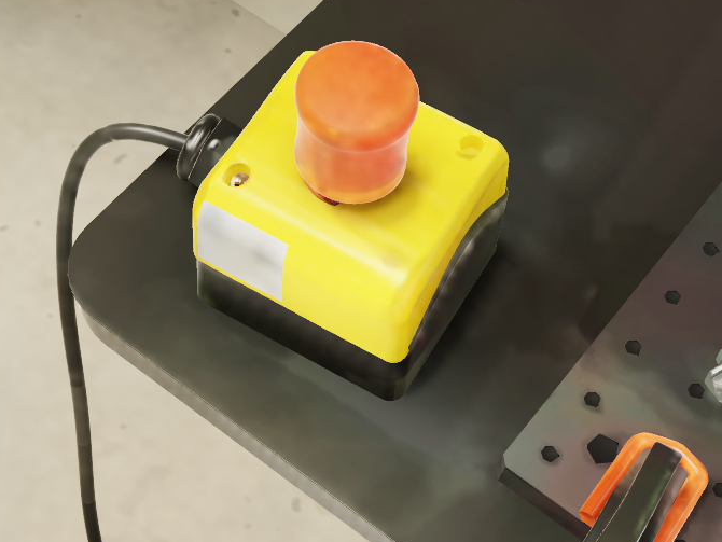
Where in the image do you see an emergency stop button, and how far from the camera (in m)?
(333, 131), 0.522 m

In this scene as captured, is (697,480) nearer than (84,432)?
Yes

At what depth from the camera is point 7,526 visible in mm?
1421

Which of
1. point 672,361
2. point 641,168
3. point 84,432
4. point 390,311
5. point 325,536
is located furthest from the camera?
point 325,536

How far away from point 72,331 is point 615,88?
0.232 meters

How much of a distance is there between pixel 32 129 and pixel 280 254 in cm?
109.6

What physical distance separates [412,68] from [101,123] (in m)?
0.998

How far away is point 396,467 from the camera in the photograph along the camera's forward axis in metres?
0.578

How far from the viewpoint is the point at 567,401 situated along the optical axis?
1.911 feet

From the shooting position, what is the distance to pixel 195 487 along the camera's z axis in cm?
145.3

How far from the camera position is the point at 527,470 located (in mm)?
568

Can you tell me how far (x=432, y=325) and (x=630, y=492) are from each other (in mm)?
87

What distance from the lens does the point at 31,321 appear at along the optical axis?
59.68 inches

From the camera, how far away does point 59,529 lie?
4.670 ft

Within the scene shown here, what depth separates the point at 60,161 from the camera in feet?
5.251

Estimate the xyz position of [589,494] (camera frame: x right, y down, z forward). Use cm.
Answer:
(7.3, 7.1, 56.6)

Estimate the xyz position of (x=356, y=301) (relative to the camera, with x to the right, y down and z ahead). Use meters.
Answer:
(-0.001, 0.009, 0.553)

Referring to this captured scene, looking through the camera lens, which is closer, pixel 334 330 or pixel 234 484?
pixel 334 330
